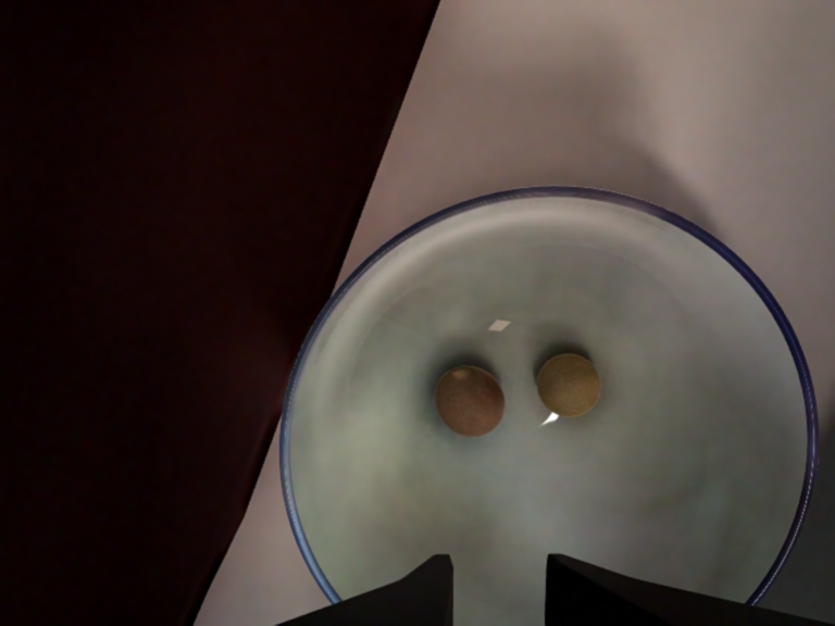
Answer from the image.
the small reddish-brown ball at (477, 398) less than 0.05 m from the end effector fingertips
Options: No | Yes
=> No
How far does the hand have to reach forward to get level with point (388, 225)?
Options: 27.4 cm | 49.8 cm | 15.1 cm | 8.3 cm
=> 15.1 cm
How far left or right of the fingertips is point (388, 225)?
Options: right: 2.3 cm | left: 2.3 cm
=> left: 2.3 cm
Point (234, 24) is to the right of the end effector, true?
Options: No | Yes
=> No
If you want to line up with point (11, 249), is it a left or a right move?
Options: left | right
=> left
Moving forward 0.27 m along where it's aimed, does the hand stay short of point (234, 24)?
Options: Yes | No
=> No
